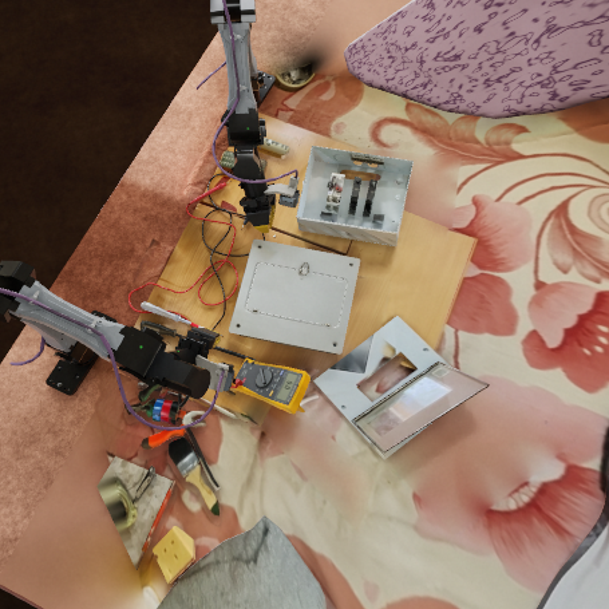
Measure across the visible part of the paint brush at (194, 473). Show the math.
True span ≈ 18.8 cm
Edge pixels: (174, 440), (219, 514)
Span in pixels = √((219 − 174)² + (514 − 440)²) = 87 px
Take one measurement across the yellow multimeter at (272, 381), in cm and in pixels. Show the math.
True span ≈ 8.7 cm
Edge pixels: (267, 402), (277, 365)
Span in pixels = √((277 − 267)² + (402 − 365)²) = 38 px
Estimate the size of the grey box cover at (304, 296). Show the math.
True span ≈ 26.2 cm
Edge pixels: (241, 284), (350, 306)
Span in pixels = √((350 − 241)² + (306 − 284)²) = 111 px
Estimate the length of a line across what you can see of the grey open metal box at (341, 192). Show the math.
True span ≈ 26.7 cm
Edge pixels: (302, 186), (404, 203)
Span in pixels = √((404 − 302)² + (203 − 186)²) = 103 px
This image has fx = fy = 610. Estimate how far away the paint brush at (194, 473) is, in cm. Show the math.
Depth = focal length × true span / span in pixels = 610 × 18.8 / 87 = 131.8 cm
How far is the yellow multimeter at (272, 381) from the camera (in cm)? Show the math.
Depth = focal length × true span / span in pixels = 610 × 8.7 / 38 = 139.7 cm
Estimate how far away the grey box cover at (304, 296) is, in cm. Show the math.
Depth = focal length × true span / span in pixels = 610 × 26.2 / 111 = 144.0 cm
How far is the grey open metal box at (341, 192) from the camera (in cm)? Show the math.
Depth = focal length × true span / span in pixels = 610 × 26.7 / 103 = 158.1 cm
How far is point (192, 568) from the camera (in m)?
1.22
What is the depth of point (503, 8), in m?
1.71
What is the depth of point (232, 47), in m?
1.25
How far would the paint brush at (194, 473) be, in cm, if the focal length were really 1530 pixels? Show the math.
Depth = focal length × true span / span in pixels = 1530 × 18.8 / 87 = 330.6 cm
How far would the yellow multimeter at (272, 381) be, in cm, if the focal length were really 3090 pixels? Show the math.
Depth = focal length × true span / span in pixels = 3090 × 8.7 / 38 = 707.4 cm
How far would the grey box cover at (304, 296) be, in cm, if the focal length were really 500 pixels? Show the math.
Depth = focal length × true span / span in pixels = 500 × 26.2 / 111 = 118.0 cm
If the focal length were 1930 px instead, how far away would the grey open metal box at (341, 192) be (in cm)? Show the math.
Depth = focal length × true span / span in pixels = 1930 × 26.7 / 103 = 500.3 cm
